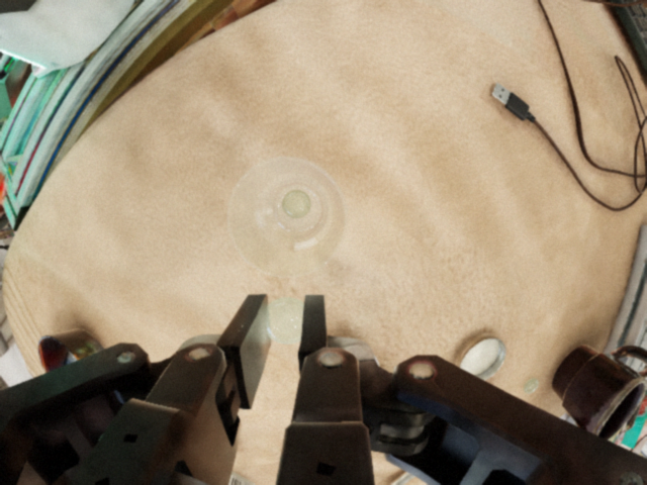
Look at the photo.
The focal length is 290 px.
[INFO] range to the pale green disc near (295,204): 16.1 centimetres
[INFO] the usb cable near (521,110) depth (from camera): 15.3 centimetres
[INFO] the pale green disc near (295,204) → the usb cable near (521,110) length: 16.9 centimetres
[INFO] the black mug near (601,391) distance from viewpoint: 13.6 centimetres
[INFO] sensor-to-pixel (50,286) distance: 19.0 centimetres
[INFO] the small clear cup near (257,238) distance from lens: 14.0 centimetres
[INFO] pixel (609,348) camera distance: 19.4 centimetres
